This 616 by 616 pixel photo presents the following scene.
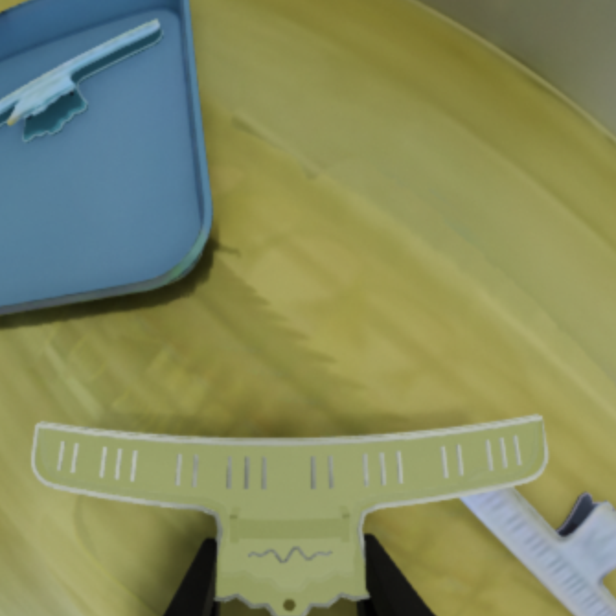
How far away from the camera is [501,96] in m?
0.189

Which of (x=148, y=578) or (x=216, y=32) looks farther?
(x=216, y=32)

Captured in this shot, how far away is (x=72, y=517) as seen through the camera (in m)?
0.155

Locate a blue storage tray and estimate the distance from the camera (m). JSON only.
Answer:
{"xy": [124, 223], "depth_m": 0.175}

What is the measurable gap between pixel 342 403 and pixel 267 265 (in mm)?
62

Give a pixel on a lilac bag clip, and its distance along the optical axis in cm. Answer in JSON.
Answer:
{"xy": [543, 547], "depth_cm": 14.6}

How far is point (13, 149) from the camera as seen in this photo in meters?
0.182

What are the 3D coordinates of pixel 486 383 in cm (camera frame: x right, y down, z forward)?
(7.2, 3.2, 16.6)

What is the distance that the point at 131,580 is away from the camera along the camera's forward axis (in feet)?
0.496

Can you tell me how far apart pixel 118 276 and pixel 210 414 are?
69 mm

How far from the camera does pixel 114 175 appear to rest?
179 millimetres

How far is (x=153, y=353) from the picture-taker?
0.552ft

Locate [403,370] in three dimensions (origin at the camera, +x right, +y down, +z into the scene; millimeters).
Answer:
(37, 25, 167)

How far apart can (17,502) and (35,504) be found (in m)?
0.011

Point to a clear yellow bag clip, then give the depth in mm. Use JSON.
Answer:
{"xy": [306, 537], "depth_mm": 98}

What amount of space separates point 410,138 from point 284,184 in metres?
0.063

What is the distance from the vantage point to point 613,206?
17.9 centimetres

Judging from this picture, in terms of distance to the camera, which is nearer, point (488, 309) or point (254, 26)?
point (488, 309)

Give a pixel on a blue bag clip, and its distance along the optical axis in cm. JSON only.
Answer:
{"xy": [43, 100], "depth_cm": 16.8}

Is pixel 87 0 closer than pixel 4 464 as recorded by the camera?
No

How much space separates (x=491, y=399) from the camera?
0.165 metres
